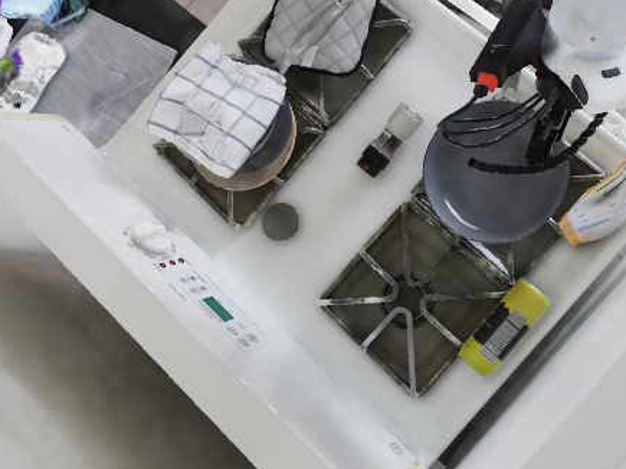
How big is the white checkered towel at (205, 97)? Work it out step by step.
Physical size ≈ 15.2 cm
Edges: (171, 75), (263, 134)
Size in pixels = √((263 − 171)² + (134 − 75)²) = 109 px
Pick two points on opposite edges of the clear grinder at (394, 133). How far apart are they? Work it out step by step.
Physical size ≈ 8.1 cm
Edges: (380, 151), (414, 110)
Size in pixels = √((414 − 380)² + (151 − 110)²) = 53 px
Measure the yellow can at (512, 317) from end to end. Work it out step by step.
Physical size ≈ 14.5 cm
Edges: (470, 368), (537, 289)
Size in pixels = √((537 − 470)² + (368 − 289)²) = 104 px
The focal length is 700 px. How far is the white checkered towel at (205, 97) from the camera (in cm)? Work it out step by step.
Depth = focal length × physical size / size in pixels = 700 × 15.2 / 109 = 97.6 cm
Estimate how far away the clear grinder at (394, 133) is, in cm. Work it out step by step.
Depth = focal length × physical size / size in pixels = 700 × 8.1 / 53 = 107.0 cm
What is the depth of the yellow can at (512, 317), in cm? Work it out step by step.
Depth = focal length × physical size / size in pixels = 700 × 14.5 / 104 = 97.6 cm
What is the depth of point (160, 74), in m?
1.385
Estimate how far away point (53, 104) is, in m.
1.424
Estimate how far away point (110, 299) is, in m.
0.855
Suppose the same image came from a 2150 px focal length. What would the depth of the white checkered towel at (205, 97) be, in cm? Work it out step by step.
Depth = focal length × physical size / size in pixels = 2150 × 15.2 / 109 = 299.8 cm
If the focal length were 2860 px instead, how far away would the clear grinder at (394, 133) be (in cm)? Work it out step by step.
Depth = focal length × physical size / size in pixels = 2860 × 8.1 / 53 = 437.1 cm
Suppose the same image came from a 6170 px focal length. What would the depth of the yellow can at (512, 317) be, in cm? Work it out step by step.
Depth = focal length × physical size / size in pixels = 6170 × 14.5 / 104 = 860.2 cm
